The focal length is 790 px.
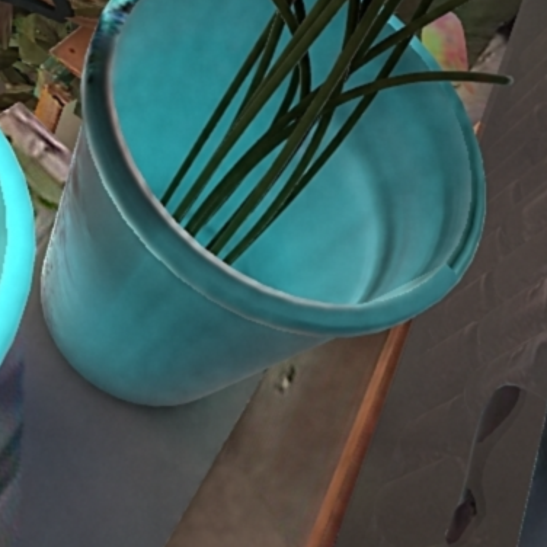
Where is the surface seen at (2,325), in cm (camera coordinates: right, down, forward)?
(-8.7, 1.6, 24.7)

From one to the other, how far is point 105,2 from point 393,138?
296 mm

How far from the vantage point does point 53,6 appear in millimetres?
589

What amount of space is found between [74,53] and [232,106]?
201 mm

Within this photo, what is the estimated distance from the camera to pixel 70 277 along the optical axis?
0.40 metres

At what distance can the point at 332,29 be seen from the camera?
0.41 m

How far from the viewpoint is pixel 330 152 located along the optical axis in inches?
15.49

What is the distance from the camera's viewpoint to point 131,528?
45.3 centimetres

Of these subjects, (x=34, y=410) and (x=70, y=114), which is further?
(x=70, y=114)

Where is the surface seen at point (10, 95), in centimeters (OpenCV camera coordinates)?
(-28.7, -19.5, 83.8)

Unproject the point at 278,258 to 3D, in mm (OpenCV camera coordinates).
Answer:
(3, -10, 523)

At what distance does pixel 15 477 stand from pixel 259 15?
0.939ft

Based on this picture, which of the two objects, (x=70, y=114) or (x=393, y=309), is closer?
(x=393, y=309)

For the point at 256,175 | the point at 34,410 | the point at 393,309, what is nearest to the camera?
the point at 393,309

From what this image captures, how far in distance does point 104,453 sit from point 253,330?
0.589 ft

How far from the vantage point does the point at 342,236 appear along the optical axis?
0.47 meters

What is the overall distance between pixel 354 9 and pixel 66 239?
180 mm

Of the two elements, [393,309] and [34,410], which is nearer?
[393,309]

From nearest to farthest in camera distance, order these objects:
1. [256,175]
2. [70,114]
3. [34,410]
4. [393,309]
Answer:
[393,309] → [34,410] → [256,175] → [70,114]

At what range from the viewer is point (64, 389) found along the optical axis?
0.47 meters

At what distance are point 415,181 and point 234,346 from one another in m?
0.14

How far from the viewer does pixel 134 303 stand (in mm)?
357

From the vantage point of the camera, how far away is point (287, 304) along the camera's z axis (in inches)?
11.97
